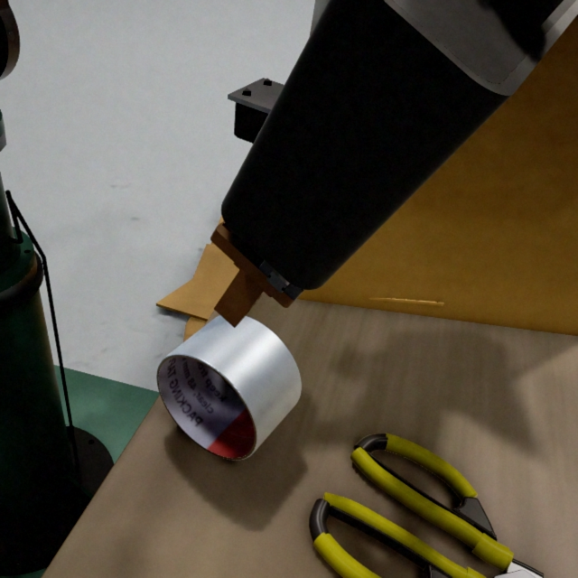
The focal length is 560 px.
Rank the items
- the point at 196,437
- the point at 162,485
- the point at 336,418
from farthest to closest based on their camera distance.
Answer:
1. the point at 336,418
2. the point at 196,437
3. the point at 162,485

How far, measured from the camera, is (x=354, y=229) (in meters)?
0.159

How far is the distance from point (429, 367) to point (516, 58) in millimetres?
343

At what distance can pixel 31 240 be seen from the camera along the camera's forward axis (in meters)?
0.616

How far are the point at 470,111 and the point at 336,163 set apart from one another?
0.122 feet

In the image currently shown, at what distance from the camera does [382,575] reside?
0.316m

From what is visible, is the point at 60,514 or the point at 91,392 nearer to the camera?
the point at 60,514

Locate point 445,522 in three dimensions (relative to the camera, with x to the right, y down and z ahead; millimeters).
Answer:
(95, 142, 337)

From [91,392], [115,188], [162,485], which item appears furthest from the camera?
[115,188]

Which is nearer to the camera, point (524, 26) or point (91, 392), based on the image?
point (524, 26)

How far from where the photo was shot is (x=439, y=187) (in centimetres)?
42.6

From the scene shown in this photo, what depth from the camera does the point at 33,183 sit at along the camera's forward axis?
2.054 metres

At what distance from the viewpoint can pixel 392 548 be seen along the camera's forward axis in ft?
1.068

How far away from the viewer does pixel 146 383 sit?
1385 mm

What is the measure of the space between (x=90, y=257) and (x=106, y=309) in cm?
25.8

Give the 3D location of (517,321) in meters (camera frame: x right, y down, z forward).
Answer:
(0.208, 0.030, 0.507)

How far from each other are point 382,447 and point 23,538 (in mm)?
657

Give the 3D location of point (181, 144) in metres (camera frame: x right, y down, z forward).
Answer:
(-0.478, -0.647, 2.479)

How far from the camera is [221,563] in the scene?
12.19 inches

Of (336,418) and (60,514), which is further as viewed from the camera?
(60,514)

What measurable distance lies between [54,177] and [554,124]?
205.0 cm

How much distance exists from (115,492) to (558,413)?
33.2 cm

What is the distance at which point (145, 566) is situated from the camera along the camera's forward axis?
0.302m
